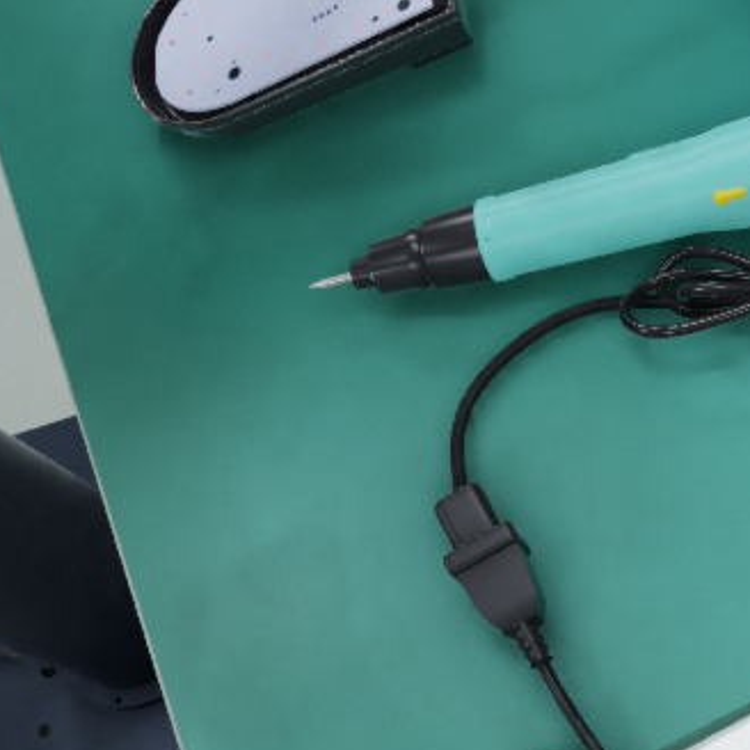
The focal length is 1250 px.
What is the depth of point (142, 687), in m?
1.160
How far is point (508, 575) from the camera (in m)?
0.462
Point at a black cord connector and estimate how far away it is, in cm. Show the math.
Position in the image: (499, 572)
Edge pixels: (476, 537), (544, 656)
Apparent span = sqrt((544 - 476)**2 + (656 - 537)**2) = 137 px
True span ~ 5.0 cm
Depth = focal length * true span / apparent span = 1250 * 5.0 / 137 = 45.6 cm
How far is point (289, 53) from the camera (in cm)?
59.8
